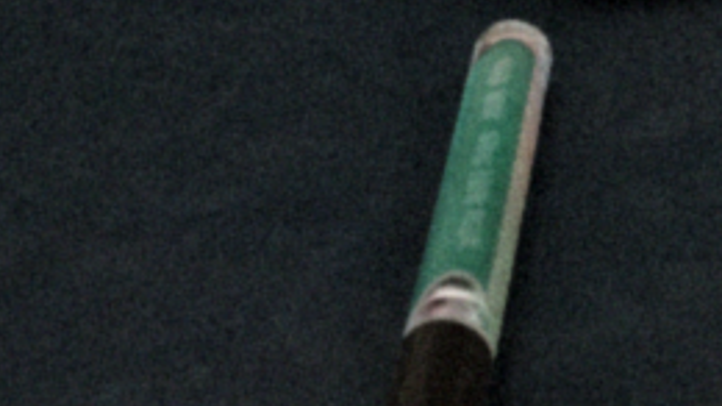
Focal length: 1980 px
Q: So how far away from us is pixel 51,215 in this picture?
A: 38.7 centimetres, roughly.
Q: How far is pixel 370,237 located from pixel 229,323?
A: Roughly 3.4 centimetres.
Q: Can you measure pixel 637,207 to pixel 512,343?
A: Looks like 4.6 centimetres.
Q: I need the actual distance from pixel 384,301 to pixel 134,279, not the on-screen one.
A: It comes to 4.8 centimetres.
